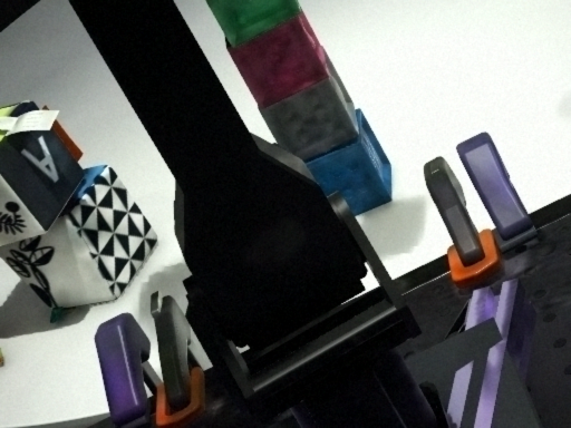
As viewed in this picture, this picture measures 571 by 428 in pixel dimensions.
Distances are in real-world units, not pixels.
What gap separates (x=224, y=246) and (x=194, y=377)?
0.816 ft

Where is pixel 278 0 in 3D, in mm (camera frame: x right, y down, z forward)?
(-5, -144, 1304)

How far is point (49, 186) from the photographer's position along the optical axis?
1415 millimetres

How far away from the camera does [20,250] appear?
145.5cm

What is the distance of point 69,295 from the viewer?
1469 millimetres

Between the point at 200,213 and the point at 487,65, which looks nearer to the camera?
the point at 200,213

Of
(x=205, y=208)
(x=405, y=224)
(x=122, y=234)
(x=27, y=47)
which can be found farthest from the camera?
(x=27, y=47)

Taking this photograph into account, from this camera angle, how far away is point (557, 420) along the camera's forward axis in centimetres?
91.8

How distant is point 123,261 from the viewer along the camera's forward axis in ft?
4.802

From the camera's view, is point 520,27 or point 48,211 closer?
point 48,211

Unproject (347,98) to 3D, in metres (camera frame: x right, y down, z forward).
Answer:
(0.045, -0.084, 1.403)

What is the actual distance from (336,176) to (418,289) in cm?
30.7

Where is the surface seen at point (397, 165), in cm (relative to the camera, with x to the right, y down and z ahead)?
(8.2, -3.6, 142.3)

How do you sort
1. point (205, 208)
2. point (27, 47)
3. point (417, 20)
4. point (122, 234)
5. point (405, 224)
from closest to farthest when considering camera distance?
point (205, 208), point (405, 224), point (122, 234), point (417, 20), point (27, 47)

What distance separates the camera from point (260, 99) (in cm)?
134.0

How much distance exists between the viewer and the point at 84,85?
1.850m

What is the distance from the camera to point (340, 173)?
1372 mm

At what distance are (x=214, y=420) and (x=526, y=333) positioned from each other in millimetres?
190

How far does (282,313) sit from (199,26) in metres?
0.997

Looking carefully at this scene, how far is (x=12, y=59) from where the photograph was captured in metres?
2.004

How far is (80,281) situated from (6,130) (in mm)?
134

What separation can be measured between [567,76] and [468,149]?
13.74 inches
